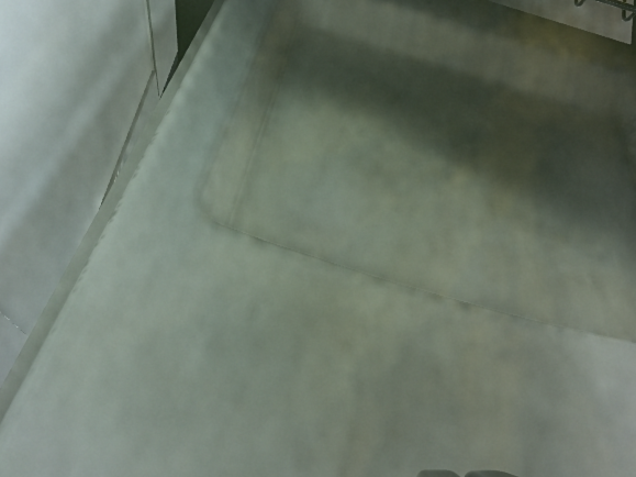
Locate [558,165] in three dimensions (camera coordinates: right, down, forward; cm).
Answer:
(18.7, -5.7, 52.9)

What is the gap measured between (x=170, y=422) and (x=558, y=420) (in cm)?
18.6

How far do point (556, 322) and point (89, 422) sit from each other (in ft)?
0.898

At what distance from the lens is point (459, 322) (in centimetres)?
36.1

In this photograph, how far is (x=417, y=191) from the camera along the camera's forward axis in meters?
0.465

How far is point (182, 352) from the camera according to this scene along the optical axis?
12.16 inches

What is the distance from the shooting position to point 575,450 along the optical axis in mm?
324

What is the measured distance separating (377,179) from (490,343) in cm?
15.1

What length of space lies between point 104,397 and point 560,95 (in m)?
0.476

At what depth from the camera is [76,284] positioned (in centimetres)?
32.3

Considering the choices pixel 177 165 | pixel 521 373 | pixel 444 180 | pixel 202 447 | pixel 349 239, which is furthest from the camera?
pixel 444 180

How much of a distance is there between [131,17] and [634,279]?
42.6 centimetres

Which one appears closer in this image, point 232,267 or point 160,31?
point 232,267

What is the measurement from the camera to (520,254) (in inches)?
17.59

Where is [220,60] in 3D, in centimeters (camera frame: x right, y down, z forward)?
(-6.8, -12.3, 47.2)

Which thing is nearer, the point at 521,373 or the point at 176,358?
the point at 176,358

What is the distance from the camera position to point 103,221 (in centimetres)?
39.3

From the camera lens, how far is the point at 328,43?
0.570 metres

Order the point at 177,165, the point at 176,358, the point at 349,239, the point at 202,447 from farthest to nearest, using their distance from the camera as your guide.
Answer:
the point at 349,239
the point at 177,165
the point at 176,358
the point at 202,447

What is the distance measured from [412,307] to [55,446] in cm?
18.4

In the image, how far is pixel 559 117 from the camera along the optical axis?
1.903 ft

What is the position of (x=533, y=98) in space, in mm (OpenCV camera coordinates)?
(187, -121, 591)
